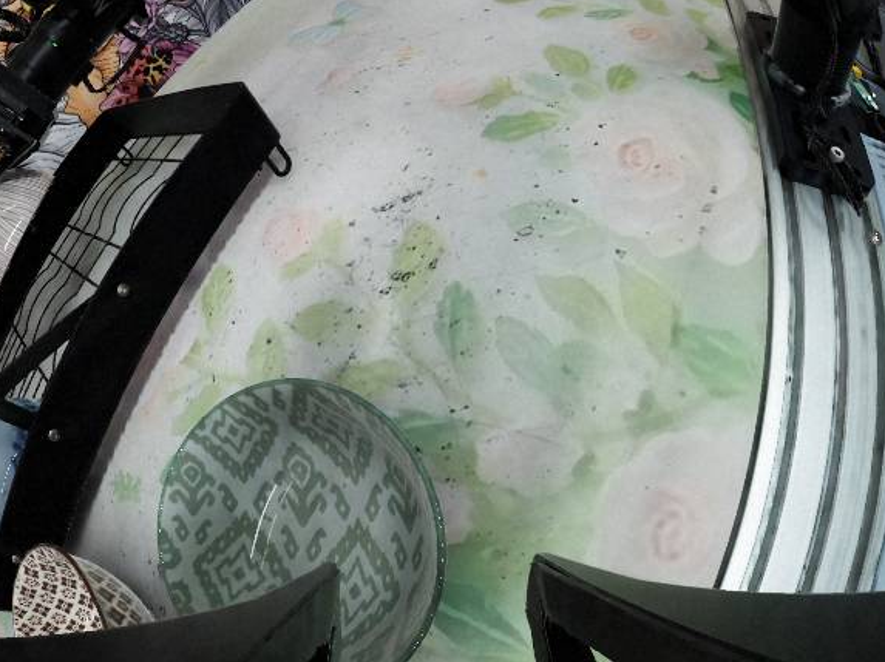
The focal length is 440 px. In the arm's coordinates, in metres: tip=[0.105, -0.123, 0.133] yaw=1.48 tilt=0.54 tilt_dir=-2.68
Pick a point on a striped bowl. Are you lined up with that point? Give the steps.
Striped bowl: at (0, 206)
Spot straight below the gripper: (497, 553)
Error right in the picture ≈ -0.286 m
Error up in the picture ≈ 0.165 m
Picture right, in the arm's axes = (cos(yaw), sin(yaw)) = (cos(1.48), sin(1.48)) = (0.091, 0.996)
Picture up, in the arm's axes = (-sin(yaw), cos(yaw)) = (-0.996, 0.091)
Move = error right × picture right + error up × picture up = -0.286 × (0.091, 0.996) + 0.165 × (-0.996, 0.091) = (-0.190, -0.270) m
Target = tip + move = (0.105, -0.123) + (-0.190, -0.270) = (-0.085, -0.393) m
Length of the move = √((-0.190)² + (-0.270)²) = 0.330 m
Lined up (within 0.02 m)? 0.330 ≥ 0.02, so no
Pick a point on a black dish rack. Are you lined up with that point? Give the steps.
Black dish rack: at (70, 422)
Spot straight below the gripper: (497, 553)
Error right in the picture ≈ -0.225 m
Error up in the picture ≈ 0.045 m
Picture right, in the arm's axes = (cos(yaw), sin(yaw)) = (cos(1.48), sin(1.48)) = (0.091, 0.996)
Picture up, in the arm's axes = (-sin(yaw), cos(yaw)) = (-0.996, 0.091)
Move = error right × picture right + error up × picture up = -0.225 × (0.091, 0.996) + 0.045 × (-0.996, 0.091) = (-0.065, -0.220) m
Target = tip + move = (0.105, -0.123) + (-0.065, -0.220) = (0.040, -0.343) m
Length of the move = √((-0.065)² + (-0.220)²) = 0.229 m
Lined up (within 0.02 m)? 0.229 ≥ 0.02, so no
